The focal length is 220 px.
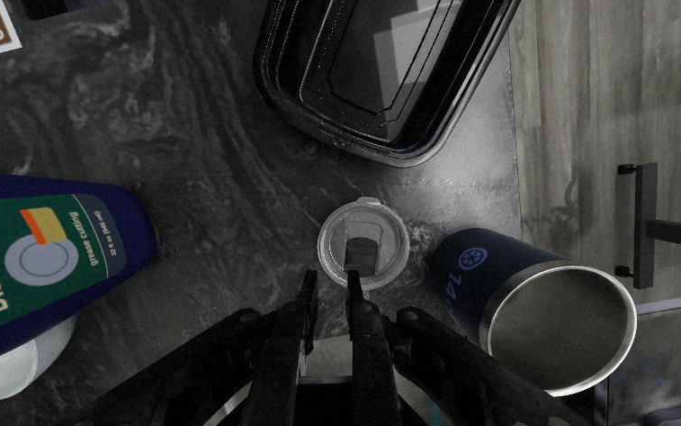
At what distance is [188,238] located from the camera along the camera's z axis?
0.226m

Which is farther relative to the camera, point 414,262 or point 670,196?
point 670,196

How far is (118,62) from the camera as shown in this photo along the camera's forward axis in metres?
0.198

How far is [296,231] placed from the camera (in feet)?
0.740

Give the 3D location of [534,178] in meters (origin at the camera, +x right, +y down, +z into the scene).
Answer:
(0.953, -0.169, 1.082)

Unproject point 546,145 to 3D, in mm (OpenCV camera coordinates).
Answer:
(985, -324, 1056)

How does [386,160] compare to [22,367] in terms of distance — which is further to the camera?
[22,367]

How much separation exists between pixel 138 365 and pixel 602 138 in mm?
1764

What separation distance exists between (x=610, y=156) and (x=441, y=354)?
1.638 m

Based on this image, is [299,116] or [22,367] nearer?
[299,116]

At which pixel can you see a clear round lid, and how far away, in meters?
(370, 249), 0.219 meters

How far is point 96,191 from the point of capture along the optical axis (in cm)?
18.2

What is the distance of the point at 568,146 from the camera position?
105.7 centimetres

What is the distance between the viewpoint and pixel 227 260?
0.756 ft

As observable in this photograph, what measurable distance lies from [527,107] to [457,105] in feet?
4.075

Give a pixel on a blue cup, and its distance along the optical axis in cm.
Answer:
(580,320), 16.0 cm

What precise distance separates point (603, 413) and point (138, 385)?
19.46 inches

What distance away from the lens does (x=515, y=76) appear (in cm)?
100.3

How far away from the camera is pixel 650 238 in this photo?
1.019m
